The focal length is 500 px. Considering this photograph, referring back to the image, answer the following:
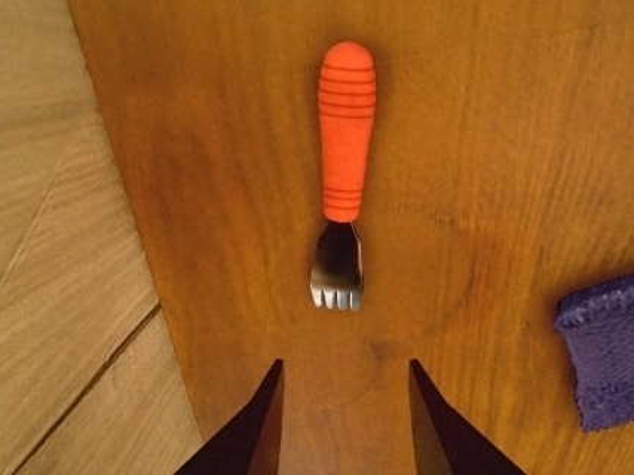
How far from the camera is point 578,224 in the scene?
0.764 feet

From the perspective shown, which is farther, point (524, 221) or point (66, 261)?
point (524, 221)

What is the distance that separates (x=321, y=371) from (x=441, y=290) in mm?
93

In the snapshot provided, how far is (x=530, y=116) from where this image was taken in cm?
20.7

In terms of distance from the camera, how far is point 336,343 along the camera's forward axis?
28.8cm

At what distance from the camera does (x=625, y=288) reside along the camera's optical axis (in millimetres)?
236

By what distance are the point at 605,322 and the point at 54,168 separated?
10.21 inches

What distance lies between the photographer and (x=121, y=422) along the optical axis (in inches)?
9.46

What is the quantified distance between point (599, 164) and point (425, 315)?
115mm

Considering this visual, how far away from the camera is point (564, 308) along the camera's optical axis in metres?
0.247

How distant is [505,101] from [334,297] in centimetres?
12.4

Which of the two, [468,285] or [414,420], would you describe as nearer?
[414,420]

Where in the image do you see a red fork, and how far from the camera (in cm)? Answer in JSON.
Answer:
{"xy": [348, 146], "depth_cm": 21.0}

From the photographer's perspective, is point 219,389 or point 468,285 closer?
point 468,285

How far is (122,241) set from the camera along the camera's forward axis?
24.4cm

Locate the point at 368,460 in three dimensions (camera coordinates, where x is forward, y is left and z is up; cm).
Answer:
(34.9, -3.7, -15.7)

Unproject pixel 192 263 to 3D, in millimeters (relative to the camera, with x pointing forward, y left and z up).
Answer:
(264, 65, -14)

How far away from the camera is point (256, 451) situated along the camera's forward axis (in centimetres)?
13.4
